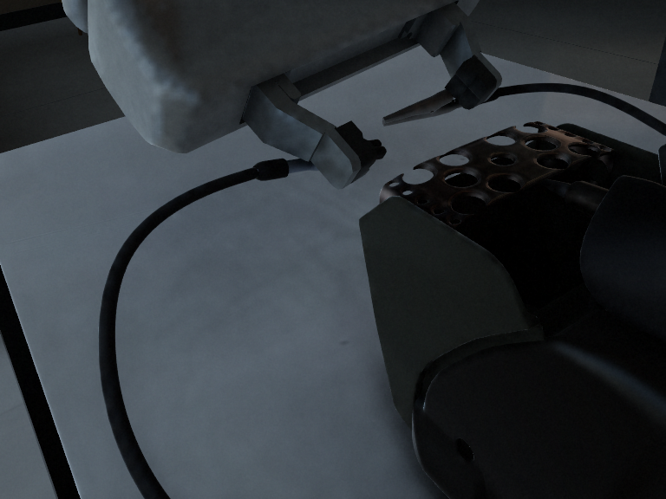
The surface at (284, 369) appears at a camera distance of 8.6 inches.
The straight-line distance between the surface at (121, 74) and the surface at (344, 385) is 5.4 inches.
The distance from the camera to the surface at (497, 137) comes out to 14.3 inches.
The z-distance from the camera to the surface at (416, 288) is 5.7 inches.
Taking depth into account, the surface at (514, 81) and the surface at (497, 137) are 3.9 inches apart.
